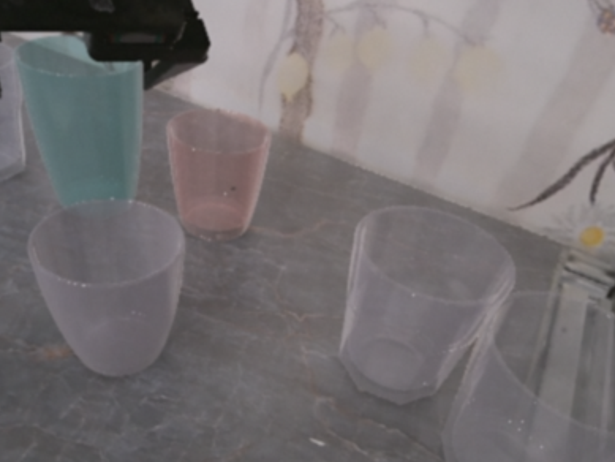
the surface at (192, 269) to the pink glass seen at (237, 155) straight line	3 inches
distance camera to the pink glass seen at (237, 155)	14 inches
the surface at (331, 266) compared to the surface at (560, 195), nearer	The surface at (331, 266)
